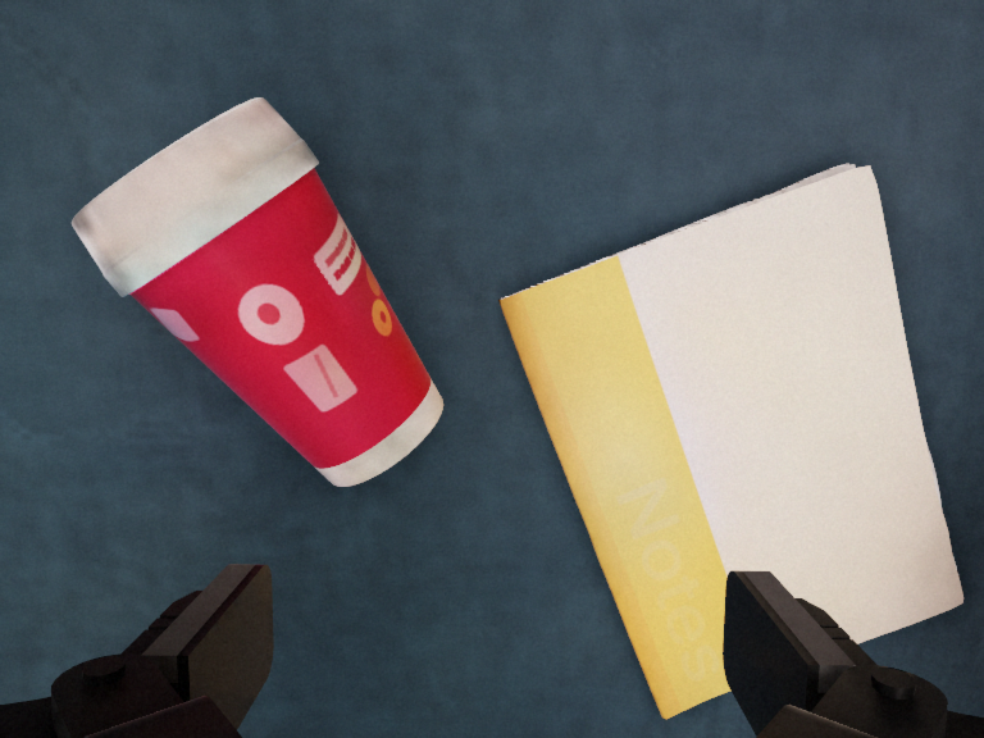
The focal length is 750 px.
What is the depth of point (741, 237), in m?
0.29
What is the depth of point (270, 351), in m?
0.23
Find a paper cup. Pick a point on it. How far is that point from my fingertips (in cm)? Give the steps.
Where the fingertips would meet: at (497, 602), depth ≈ 14.7 cm
Paper cup: at (318, 327), depth ≈ 23.7 cm
Forward = object depth - fingertip depth = 23.7 - 14.7 = 9.0 cm
Right of the fingertips ≈ -5.6 cm
Down from the fingertips ≈ -5.9 cm
Total distance = √(forward² + right² + down²) = √(9.0² + (-5.6)² + (-5.9)²) = 12.1 cm
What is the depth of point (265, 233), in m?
0.22
